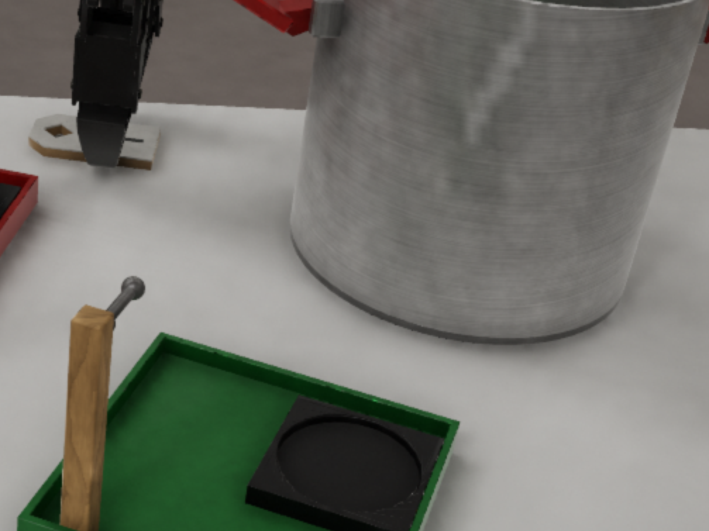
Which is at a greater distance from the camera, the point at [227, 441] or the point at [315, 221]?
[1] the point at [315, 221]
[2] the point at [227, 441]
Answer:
1
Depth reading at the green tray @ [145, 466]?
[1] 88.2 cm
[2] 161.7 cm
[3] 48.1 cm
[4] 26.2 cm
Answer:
3
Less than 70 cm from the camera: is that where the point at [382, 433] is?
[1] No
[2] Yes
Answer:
2
